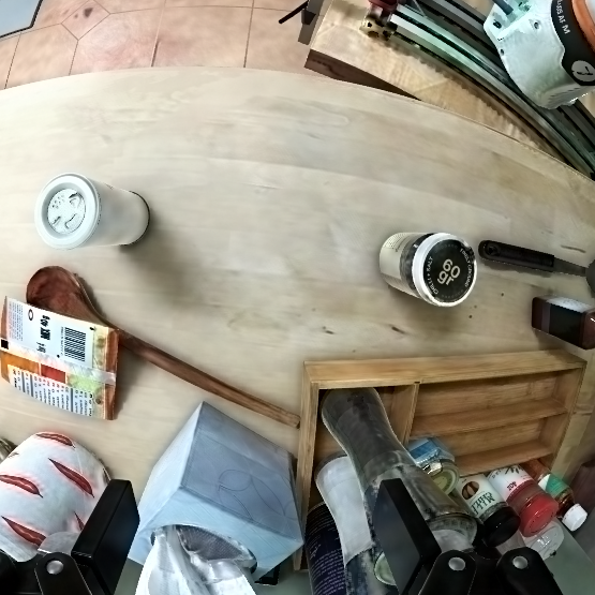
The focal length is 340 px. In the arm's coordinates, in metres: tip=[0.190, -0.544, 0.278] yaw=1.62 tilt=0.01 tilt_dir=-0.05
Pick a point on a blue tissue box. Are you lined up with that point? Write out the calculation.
Blue tissue box: pixel (216, 512)
Going straight down, the gripper lands at: (254, 334)
Offset right in the picture ~ -0.028 m
Offset up in the picture ~ -0.095 m
Picture right, in the arm's axes = (cos(yaw), sin(yaw)) = (cos(1.62), sin(1.62)) = (-0.049, 0.999)
Picture up, in the arm's axes = (-sin(yaw), cos(yaw)) = (-0.999, -0.049)
Move = offset right * picture right + offset up * picture up = -0.028 * (-0.049, 0.999) + (-0.095) * (-0.999, -0.049) = (0.096, -0.023) m
Target = tip + move = (0.190, -0.544) + (0.096, -0.023) = (0.286, -0.567) m
Distance to move = sqrt(0.096**2 + (-0.023)**2) = 0.099 m
Lined up (within 0.02 m)? 0.099 >= 0.02, so no
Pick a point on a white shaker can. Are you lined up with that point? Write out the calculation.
White shaker can: pixel (70, 220)
Going straight down, the gripper lands at: (254, 334)
Offset right in the picture ~ -0.117 m
Offset up in the picture ~ 0.104 m
Picture right, in the arm's axes = (cos(yaw), sin(yaw)) = (cos(1.62), sin(1.62)) = (-0.049, 0.999)
Picture up, in the arm's axes = (-sin(yaw), cos(yaw)) = (-0.999, -0.049)
Move = offset right * picture right + offset up * picture up = -0.117 * (-0.049, 0.999) + 0.104 * (-0.999, -0.049) = (-0.098, -0.122) m
Target = tip + move = (0.190, -0.544) + (-0.098, -0.122) = (0.092, -0.666) m
Distance to move = sqrt((-0.098)**2 + (-0.122)**2) = 0.156 m
Lined up (within 0.02 m)? 0.156 >= 0.02, so no
